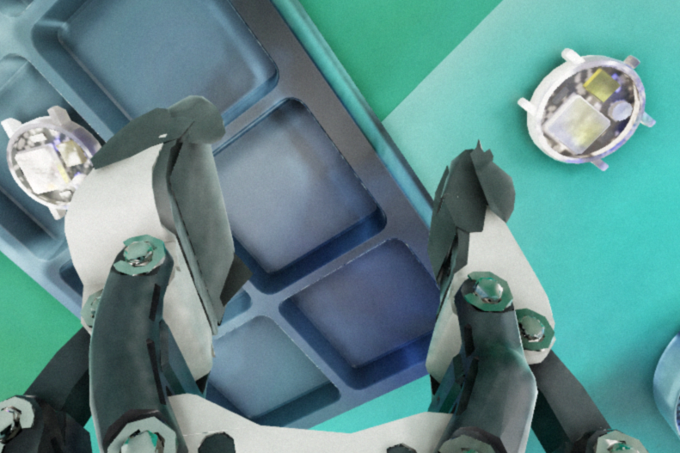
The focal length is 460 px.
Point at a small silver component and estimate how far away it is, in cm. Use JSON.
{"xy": [590, 92], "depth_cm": 16.0}
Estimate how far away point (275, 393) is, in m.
0.24
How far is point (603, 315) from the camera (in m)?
0.21
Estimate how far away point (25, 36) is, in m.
0.15
